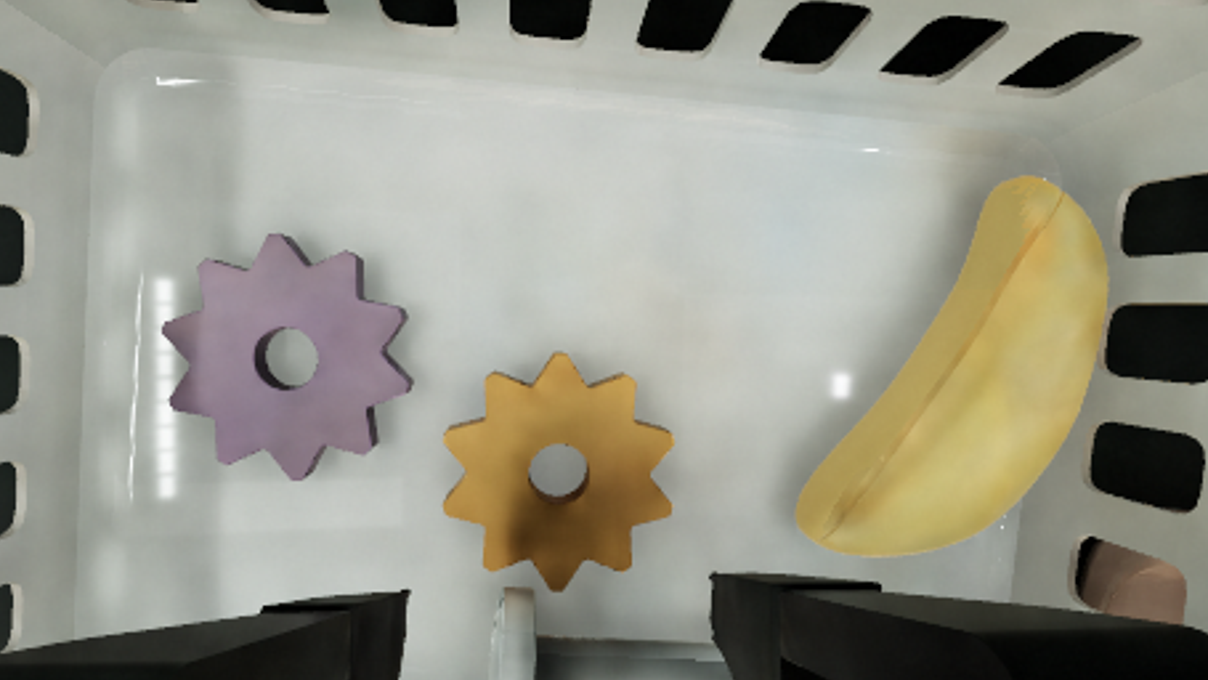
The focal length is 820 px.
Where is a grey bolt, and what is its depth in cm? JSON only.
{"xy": [696, 676], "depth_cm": 17.5}
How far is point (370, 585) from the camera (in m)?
0.192
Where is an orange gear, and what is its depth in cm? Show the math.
Pixel: (476, 447)
Edges: (558, 351), (558, 591)
Span in the image = 591 − 351 = 240 px
Real span ≈ 5.4 cm
Distance from the camera = focal length × real span / span in the image = 820 × 5.4 / 240 = 18.4 cm
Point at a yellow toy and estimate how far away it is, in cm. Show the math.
Pixel: (954, 476)
Edges: (874, 557), (1088, 220)
Span in the image = √((1088 − 874)² + (557 − 220)²) = 399 px
Real span ≈ 8.3 cm
Distance from the camera = focal length × real span / span in the image = 820 × 8.3 / 399 = 17.1 cm
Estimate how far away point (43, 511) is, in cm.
17.5
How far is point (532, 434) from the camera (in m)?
0.182
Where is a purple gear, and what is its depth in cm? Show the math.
Pixel: (208, 343)
Edges: (278, 234), (297, 480)
Span in the image = √((297 − 278)² + (480 − 234)²) = 247 px
Real span ≈ 5.4 cm
Distance from the camera = focal length × real span / span in the image = 820 × 5.4 / 247 = 17.9 cm
